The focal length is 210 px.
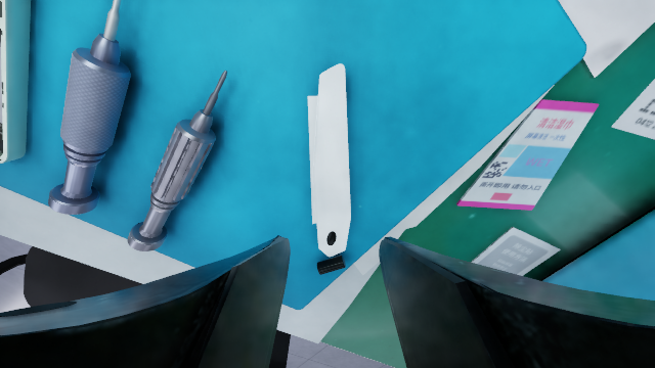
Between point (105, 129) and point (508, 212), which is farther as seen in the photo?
point (508, 212)

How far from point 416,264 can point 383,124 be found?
0.07 metres

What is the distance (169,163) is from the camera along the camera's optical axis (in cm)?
9.6

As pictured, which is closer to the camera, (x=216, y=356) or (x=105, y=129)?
(x=216, y=356)

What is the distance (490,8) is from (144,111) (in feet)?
0.50

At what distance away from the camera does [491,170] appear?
113 mm

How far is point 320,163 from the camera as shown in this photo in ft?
0.34

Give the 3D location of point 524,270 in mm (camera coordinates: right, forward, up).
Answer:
(142, 152, -62)

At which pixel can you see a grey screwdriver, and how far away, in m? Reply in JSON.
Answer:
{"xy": [175, 161], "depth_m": 0.094}

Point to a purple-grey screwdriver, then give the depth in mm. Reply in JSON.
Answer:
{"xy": [89, 131], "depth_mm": 89}

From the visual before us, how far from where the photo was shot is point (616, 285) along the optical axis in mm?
115

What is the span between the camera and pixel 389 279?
0.09 m

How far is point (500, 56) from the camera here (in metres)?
0.09

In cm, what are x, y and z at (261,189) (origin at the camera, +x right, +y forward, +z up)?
(-3.7, 11.9, -0.3)

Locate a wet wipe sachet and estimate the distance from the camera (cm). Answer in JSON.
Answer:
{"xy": [530, 151], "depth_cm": 10.8}

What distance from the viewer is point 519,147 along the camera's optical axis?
0.11 metres

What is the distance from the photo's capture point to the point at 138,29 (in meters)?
0.08

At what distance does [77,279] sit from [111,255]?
699 mm

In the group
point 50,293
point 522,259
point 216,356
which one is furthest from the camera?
point 50,293

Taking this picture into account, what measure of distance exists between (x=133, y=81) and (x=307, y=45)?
0.08m
